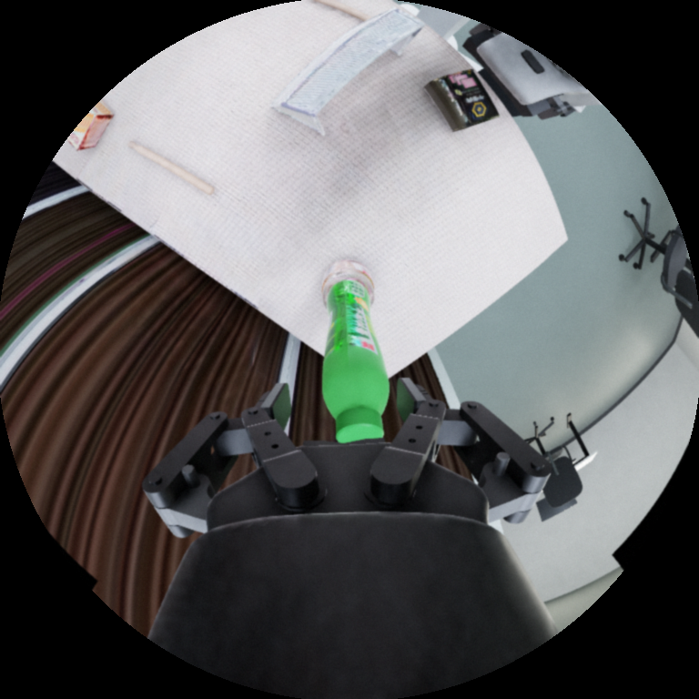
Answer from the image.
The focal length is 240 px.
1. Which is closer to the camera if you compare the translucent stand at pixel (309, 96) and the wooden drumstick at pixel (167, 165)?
translucent stand
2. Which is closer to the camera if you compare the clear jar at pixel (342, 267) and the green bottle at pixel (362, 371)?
green bottle
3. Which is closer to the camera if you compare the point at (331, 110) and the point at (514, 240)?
point at (331, 110)
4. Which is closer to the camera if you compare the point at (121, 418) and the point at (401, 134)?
point at (121, 418)
